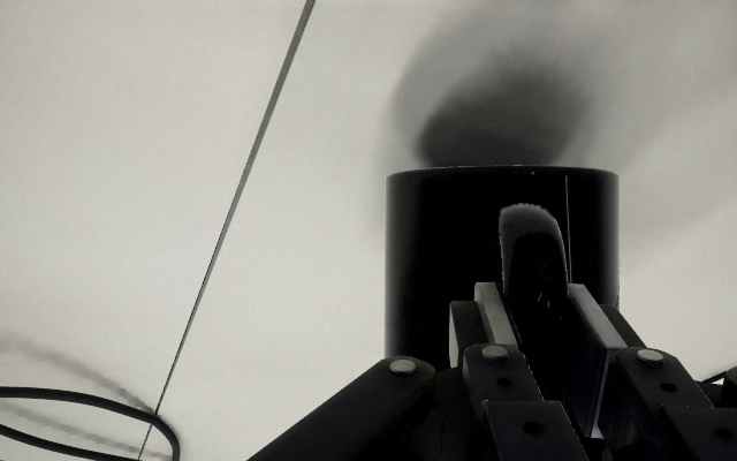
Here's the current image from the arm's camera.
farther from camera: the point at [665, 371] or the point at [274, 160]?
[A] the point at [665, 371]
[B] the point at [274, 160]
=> [B]
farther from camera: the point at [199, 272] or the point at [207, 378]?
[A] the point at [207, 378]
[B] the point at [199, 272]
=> [A]
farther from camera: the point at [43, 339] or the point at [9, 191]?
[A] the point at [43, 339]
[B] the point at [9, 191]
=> [A]
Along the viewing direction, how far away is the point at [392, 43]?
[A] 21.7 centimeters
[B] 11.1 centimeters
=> [A]
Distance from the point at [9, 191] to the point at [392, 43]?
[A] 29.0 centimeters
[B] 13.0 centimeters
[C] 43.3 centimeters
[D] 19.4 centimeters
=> [D]
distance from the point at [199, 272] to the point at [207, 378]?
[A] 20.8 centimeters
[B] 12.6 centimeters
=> [B]
